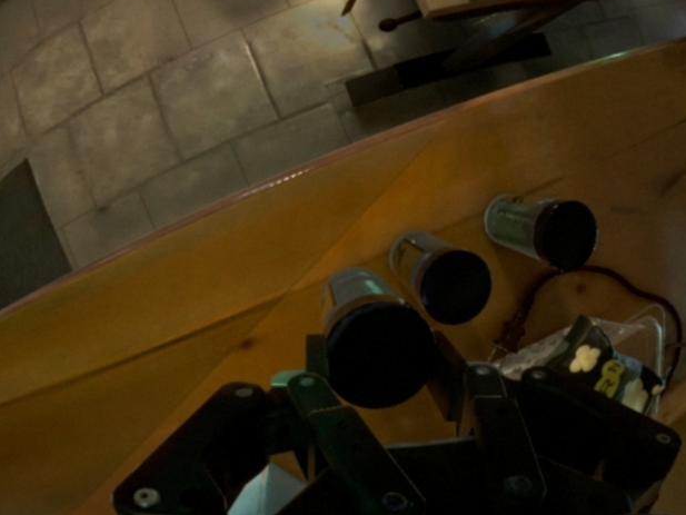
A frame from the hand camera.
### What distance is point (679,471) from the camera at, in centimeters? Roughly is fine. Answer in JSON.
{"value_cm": 29}

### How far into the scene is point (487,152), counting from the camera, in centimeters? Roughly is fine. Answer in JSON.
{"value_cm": 31}

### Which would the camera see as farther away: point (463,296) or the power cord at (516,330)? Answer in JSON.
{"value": "power cord at (516,330)"}

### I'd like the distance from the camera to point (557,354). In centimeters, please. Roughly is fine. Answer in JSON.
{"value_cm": 25}

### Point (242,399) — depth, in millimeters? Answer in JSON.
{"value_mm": 107}

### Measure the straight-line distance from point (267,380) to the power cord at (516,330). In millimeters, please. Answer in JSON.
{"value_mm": 210}

